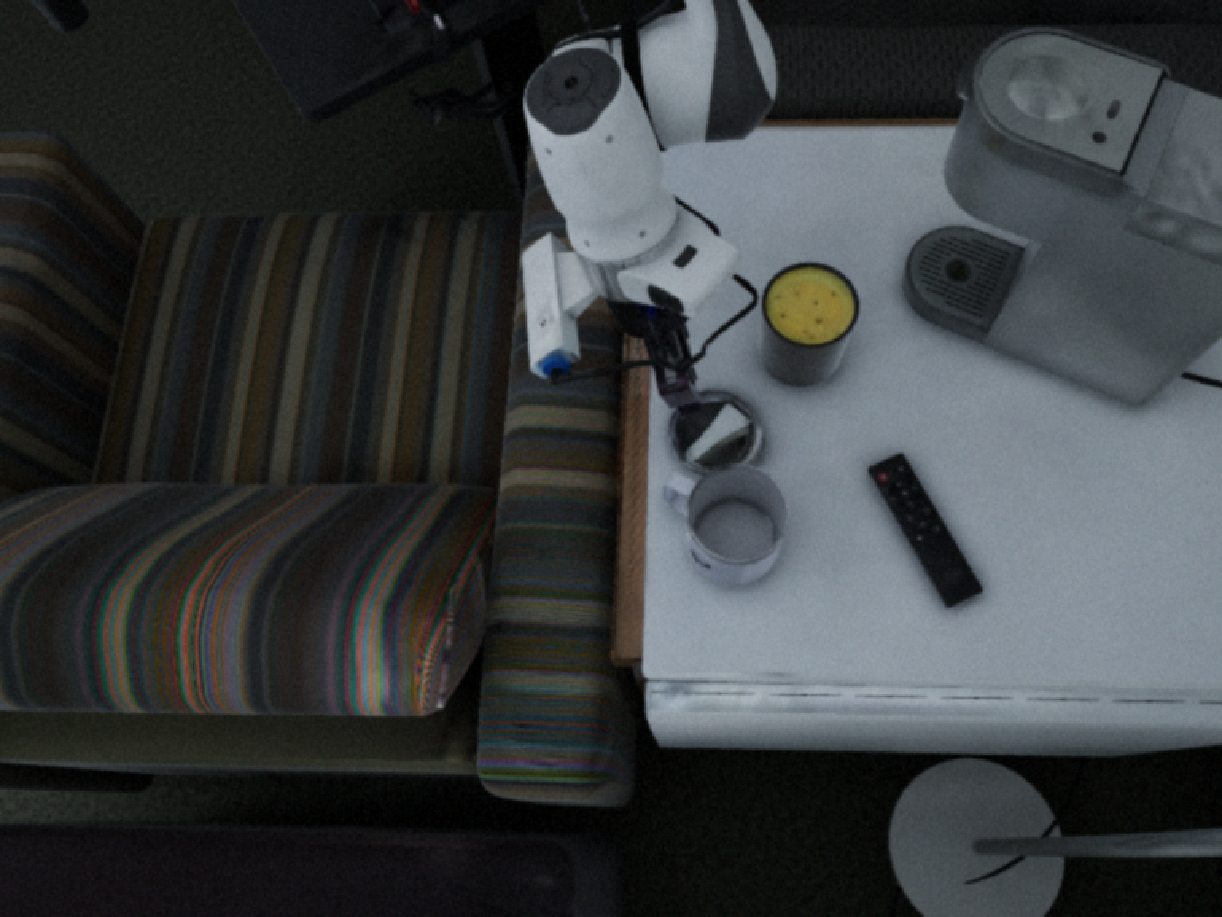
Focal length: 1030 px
Operator: Before I pick it up, is the dark cylindrical container wider than 130 mm?
Robot: no
Operator: what length is the dark cylindrical container
Robot: 125 mm
Operator: The black remote control — depth?
Robot: 959 mm
Operator: How wide must the gripper open to fit around the tumbler mug @ (726, 538)?
Robot: 90 mm
Operator: Need depth of the gray coffee maker from the camera.
Robot: 780 mm
